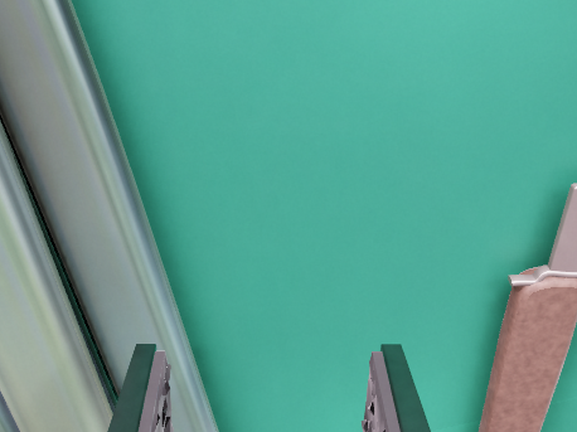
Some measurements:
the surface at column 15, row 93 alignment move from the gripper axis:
left by 7 cm / up by 4 cm
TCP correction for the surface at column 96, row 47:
left by 5 cm / up by 5 cm
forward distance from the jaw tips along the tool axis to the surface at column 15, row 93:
6 cm
